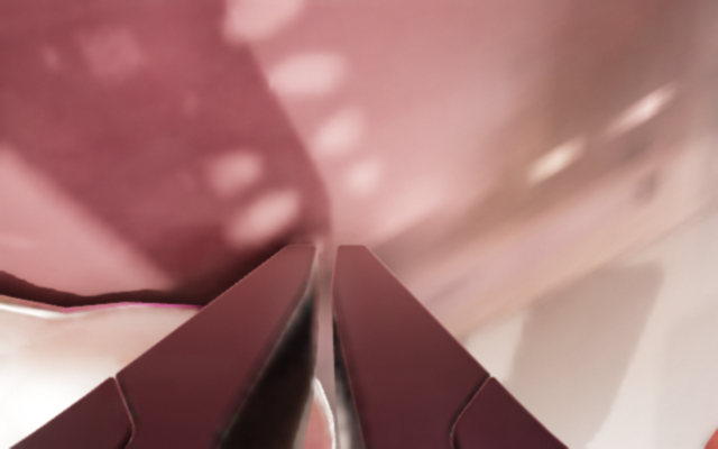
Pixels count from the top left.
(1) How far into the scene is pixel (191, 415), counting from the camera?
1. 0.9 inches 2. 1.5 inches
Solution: 2. 1.5 inches
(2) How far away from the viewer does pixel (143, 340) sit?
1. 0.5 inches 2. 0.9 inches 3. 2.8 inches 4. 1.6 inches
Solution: 3. 2.8 inches
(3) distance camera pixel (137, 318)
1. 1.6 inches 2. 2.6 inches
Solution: 2. 2.6 inches
